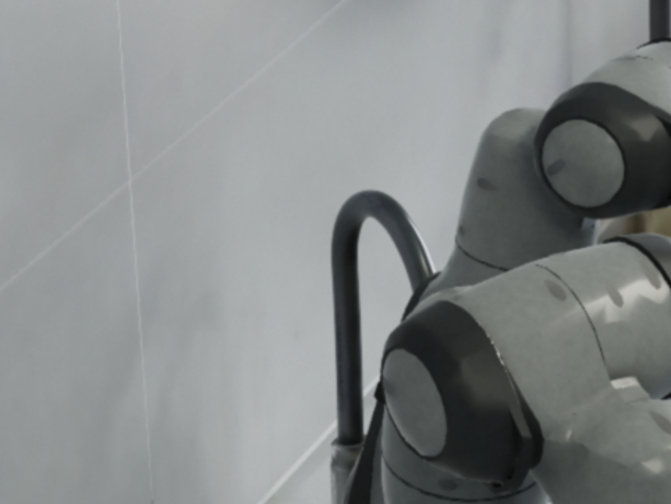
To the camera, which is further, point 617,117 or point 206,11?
point 206,11

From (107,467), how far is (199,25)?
38.5cm

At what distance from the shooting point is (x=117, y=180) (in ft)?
10.457

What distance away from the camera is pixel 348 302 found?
11.122ft

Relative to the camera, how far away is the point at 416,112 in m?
3.788

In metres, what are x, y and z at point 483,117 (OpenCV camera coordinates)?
(0.152, -0.138, 3.962)

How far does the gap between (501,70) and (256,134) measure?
613mm

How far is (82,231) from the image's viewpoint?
314.0cm

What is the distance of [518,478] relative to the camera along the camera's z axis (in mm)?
2268

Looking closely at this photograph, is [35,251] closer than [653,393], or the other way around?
[653,393]

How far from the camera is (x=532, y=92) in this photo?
4.088 m

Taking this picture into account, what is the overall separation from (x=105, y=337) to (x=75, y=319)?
0.061m

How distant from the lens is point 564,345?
7.456 ft

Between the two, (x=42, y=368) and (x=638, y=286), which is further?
(x=42, y=368)

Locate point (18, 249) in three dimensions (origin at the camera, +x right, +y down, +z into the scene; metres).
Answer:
(-0.249, -0.002, 3.039)

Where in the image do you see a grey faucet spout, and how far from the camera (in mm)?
(347,329), 3400 mm

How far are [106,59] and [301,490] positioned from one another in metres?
0.593

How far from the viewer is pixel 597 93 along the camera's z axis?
2.850 metres
